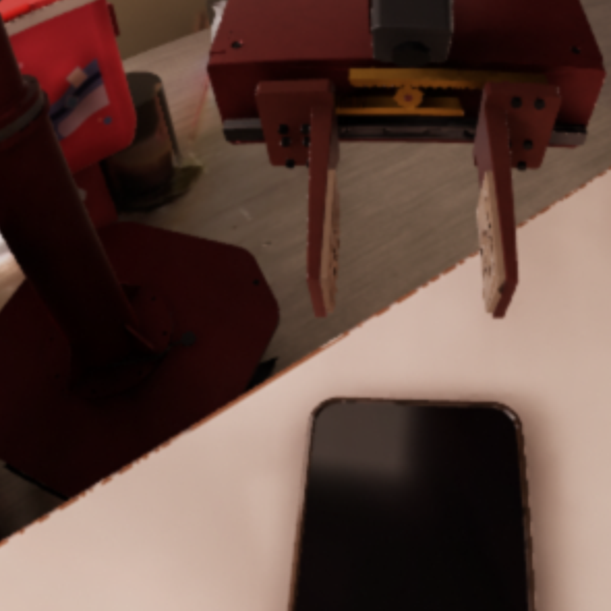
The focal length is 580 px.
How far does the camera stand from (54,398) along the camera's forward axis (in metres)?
0.940

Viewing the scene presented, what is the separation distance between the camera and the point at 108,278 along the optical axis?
0.877 meters

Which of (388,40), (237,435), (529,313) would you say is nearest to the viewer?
(388,40)

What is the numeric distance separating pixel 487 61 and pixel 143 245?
1.055 m

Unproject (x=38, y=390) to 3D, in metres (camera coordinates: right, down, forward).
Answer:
(-0.475, 0.149, 0.954)

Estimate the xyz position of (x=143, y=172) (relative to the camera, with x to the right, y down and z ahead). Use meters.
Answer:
(-0.457, -0.365, 1.565)

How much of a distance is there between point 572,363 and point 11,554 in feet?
0.743

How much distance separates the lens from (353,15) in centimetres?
19.5

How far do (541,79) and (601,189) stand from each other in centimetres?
12.6

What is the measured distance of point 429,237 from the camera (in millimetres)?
1418

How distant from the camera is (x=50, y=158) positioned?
0.687 meters

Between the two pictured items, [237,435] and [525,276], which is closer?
[237,435]

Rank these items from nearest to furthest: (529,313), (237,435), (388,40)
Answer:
(388,40) → (237,435) → (529,313)

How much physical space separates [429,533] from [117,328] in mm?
834

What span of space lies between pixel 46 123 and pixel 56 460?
518mm

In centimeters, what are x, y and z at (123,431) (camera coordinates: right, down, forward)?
(-29.4, 20.0, 89.0)

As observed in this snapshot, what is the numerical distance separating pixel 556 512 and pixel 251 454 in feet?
0.354

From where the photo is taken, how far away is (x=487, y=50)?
0.180 meters

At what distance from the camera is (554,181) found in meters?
1.522

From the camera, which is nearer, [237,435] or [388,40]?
[388,40]

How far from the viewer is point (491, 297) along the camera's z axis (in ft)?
0.529

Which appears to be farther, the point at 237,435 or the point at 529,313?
the point at 529,313

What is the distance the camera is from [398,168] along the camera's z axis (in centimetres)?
160.1
